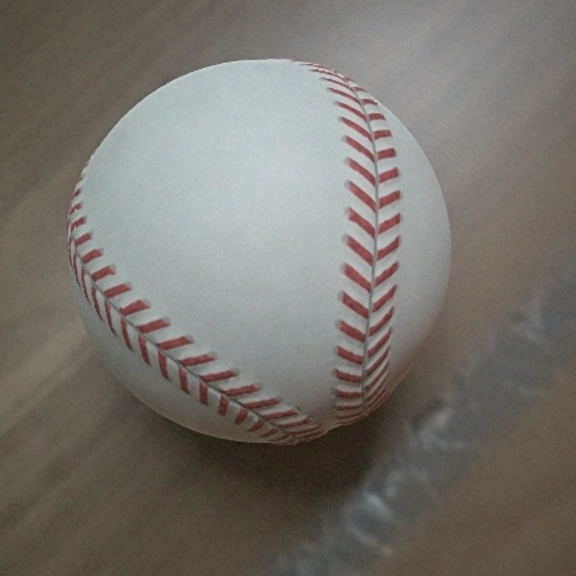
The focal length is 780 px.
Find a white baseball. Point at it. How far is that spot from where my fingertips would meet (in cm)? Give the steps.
Where the fingertips would meet: at (278, 432), depth: about 10.0 cm
White baseball: at (280, 220), depth: about 11.8 cm
Forward = object depth - fingertip depth = 11.8 - 10.0 = 1.8 cm
Right of the fingertips: about 0.0 cm
Down from the fingertips: about -2.9 cm
Distance = sqrt(forward^2 + right^2 + down^2) = sqrt(1.8^2 + 0.0^2 + (-2.9)^2) = 3.4 cm
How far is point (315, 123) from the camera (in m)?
0.124
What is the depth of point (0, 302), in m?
0.191
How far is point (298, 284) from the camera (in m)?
0.119
